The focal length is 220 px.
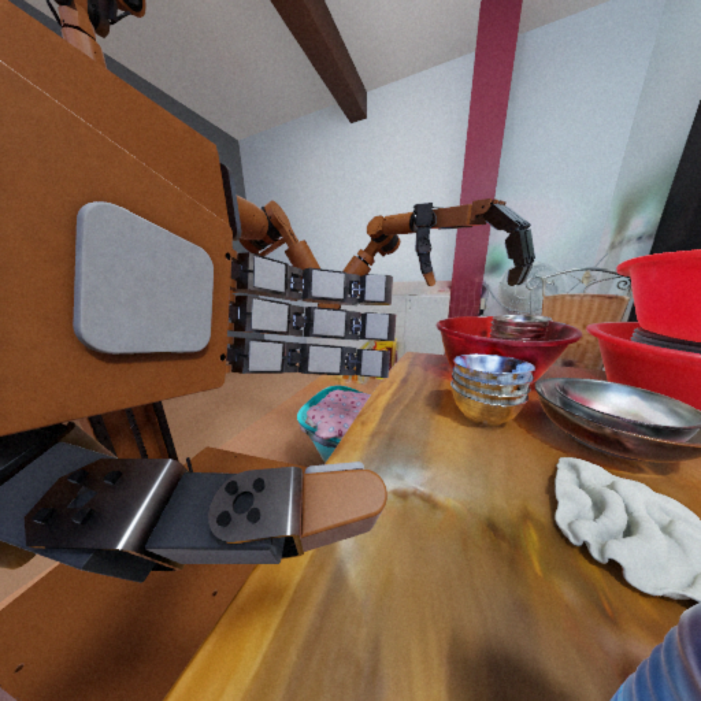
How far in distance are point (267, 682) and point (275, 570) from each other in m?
0.059

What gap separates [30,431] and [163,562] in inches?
3.00

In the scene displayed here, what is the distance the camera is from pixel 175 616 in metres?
0.469

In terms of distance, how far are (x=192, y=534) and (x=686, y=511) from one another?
43.4cm

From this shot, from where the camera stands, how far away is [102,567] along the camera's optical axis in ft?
0.210

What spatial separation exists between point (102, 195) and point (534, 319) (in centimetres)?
78.1

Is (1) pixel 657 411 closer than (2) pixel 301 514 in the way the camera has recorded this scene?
No

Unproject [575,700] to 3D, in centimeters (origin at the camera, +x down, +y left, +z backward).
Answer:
(20.8, -13.4, -13.3)

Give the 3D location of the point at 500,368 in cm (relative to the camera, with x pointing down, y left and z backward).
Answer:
(3.5, -28.1, -42.0)

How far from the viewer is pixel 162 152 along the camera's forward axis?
1.198 ft

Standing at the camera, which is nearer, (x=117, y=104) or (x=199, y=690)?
(x=199, y=690)

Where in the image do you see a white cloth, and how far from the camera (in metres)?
(640, 522), 0.207 metres

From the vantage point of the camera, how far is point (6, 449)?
83 millimetres

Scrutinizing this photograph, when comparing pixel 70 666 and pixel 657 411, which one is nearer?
pixel 657 411

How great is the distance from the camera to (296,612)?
0.171 m

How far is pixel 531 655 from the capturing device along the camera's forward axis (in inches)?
5.88

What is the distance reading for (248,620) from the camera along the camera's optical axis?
0.167m

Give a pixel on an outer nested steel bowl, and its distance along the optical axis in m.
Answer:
[609,445], 0.292 m

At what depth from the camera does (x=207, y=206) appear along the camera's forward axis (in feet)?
1.473
